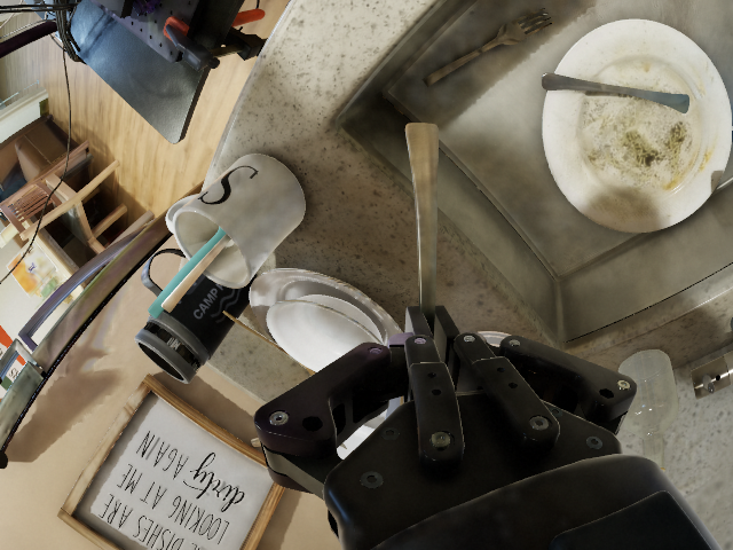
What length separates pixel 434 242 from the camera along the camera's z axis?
155 mm

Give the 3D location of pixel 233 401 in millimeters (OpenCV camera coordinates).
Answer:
(-245, 232, 527)

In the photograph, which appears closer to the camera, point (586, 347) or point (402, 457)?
point (402, 457)

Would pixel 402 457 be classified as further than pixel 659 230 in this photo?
No

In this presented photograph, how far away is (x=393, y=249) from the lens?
33.0cm

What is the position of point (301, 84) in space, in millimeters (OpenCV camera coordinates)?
(-54, -160, 236)

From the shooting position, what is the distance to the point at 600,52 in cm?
21.8

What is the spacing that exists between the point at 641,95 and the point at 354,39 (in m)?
0.317

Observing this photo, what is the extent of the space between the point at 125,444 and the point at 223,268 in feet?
1.207

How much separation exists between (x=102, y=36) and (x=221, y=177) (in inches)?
16.72

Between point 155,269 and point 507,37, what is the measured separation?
0.674 m

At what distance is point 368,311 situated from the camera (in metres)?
0.408

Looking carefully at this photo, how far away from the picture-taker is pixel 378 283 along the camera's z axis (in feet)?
1.223

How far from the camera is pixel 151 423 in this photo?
40.8cm

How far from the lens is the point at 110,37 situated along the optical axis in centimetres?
29.8

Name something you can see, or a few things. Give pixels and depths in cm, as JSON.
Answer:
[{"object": "metal utensil", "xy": [419, 134], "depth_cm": 15.2}, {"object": "fork", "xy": [510, 30], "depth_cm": 25.8}, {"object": "white mug", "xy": [263, 189], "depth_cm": 27.3}, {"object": "white dirty plate", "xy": [660, 152], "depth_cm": 26.0}]

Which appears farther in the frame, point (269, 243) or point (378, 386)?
point (269, 243)

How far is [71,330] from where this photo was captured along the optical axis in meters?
0.414
